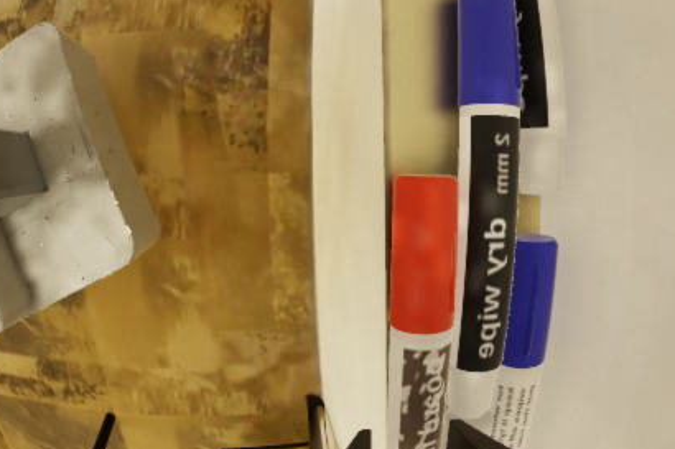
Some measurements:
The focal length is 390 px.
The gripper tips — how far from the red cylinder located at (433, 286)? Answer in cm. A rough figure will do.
5 centimetres
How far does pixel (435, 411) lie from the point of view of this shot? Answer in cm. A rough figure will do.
10 centimetres
